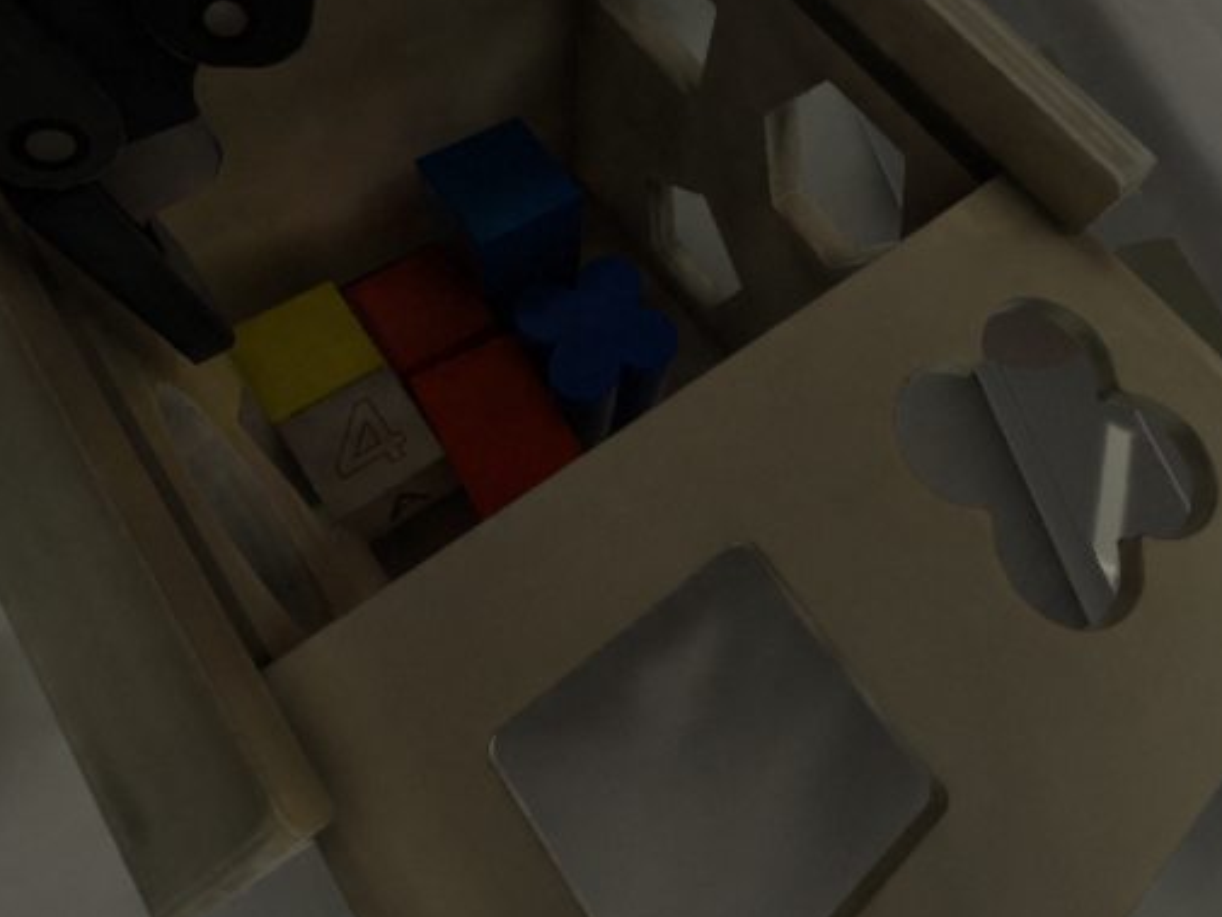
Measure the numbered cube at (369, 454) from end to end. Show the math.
Actual size ≈ 3.8 cm
Endpoints: (333, 394), (408, 517)
Apparent size = √((408 - 333)² + (517 - 394)²) = 144 px
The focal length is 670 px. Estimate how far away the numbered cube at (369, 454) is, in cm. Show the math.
Depth = focal length × actual size / apparent size = 670 × 3.8 / 144 = 17.7 cm
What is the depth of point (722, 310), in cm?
20.7
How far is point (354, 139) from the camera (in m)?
0.168
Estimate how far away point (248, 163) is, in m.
0.154
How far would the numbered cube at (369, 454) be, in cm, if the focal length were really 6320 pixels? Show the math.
Depth = focal length × actual size / apparent size = 6320 × 3.8 / 144 = 166.8 cm
